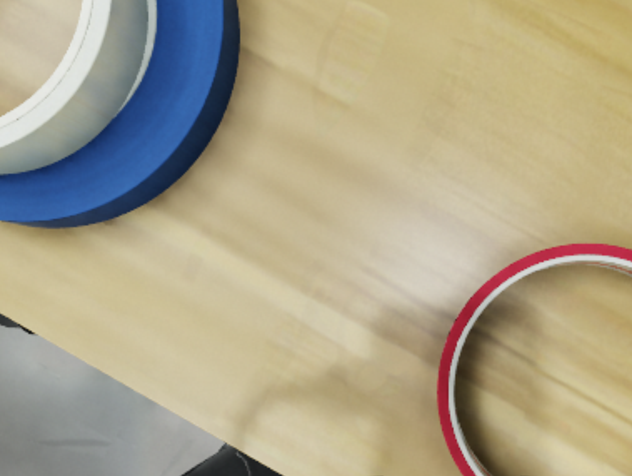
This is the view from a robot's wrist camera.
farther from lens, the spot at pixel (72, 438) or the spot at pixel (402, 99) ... the spot at pixel (72, 438)
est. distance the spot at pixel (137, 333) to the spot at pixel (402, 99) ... 4.4 in
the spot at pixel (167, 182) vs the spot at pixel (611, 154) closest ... the spot at pixel (611, 154)
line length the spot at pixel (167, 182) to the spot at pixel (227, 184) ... 0.7 in
